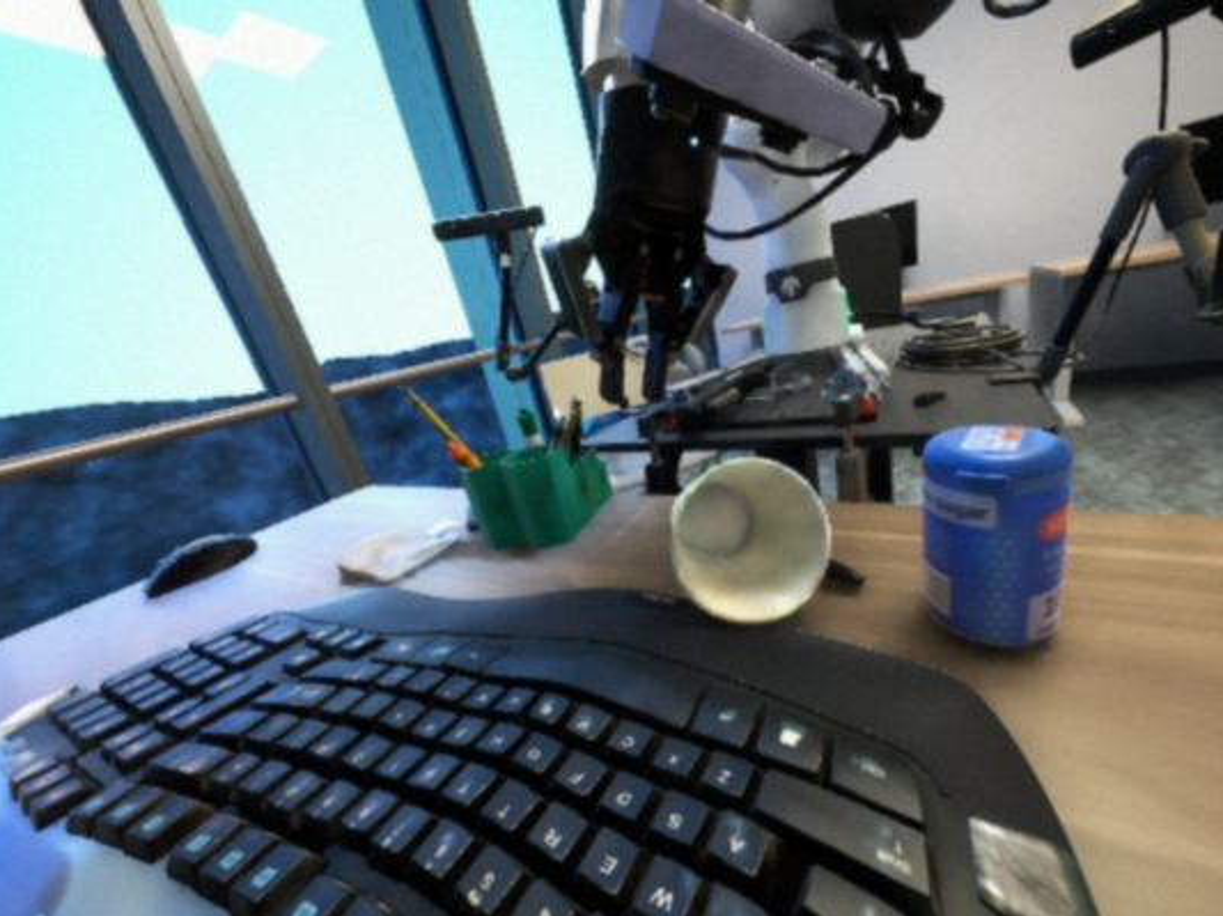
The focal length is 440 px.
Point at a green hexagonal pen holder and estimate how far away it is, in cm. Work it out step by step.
Position in the image: (570, 492)
Endpoints: (473, 511), (607, 477)
Apparent size = √((607 − 473)² + (511 − 477)²) = 138 px
Physical size ≈ 14.1 cm
Depth = focal length × physical size / apparent size = 440 × 14.1 / 138 = 45.0 cm
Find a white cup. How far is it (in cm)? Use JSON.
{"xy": [746, 533], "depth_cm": 34.1}
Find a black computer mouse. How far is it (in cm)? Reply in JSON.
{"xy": [200, 552], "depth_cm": 52.4}
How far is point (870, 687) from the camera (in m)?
0.181
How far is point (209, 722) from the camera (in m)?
0.214
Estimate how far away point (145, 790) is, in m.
0.171
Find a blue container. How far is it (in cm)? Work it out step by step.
Position in the image: (1022, 540)
Endpoints: (998, 425), (998, 645)
Apparent size = 645 − 425 = 220 px
Physical size ≈ 10.4 cm
Depth = focal length × physical size / apparent size = 440 × 10.4 / 220 = 20.8 cm
